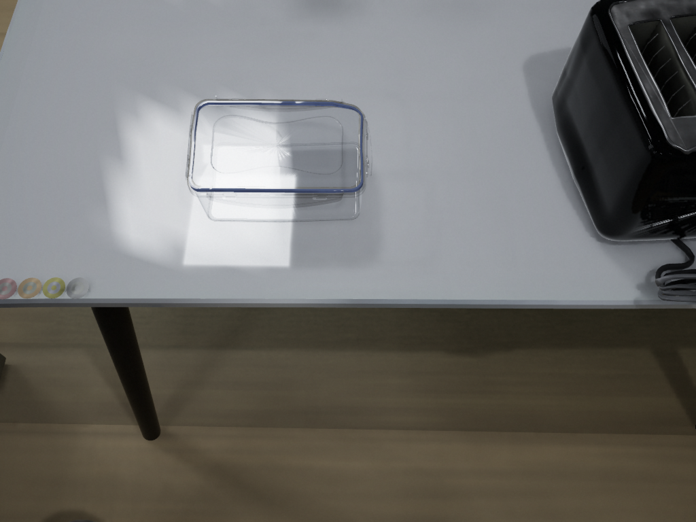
| the clear rectangular kitchenware at pixel column 316, row 147 z distance from camera | 77.7 centimetres |
| pixel column 134, row 346 camera range | 108.6 centimetres |
| nearer to lens (pixel column 128, row 355 / pixel column 571, row 136) | pixel column 571, row 136 |
